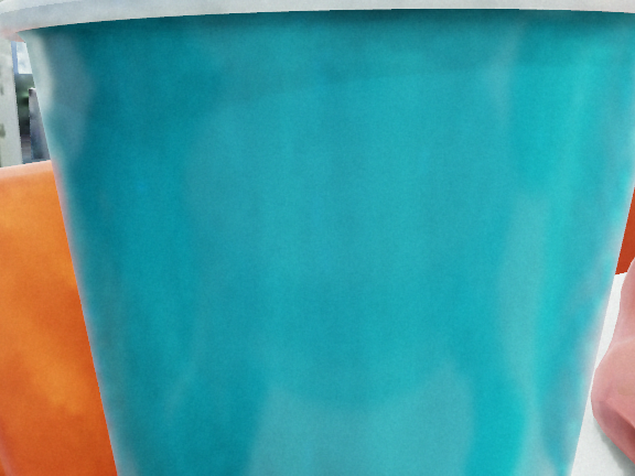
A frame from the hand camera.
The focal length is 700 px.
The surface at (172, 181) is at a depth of 70mm.
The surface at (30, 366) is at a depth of 593mm.
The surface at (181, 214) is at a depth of 70mm.
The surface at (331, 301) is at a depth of 69mm.
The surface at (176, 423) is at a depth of 81mm.
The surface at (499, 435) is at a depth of 78mm.
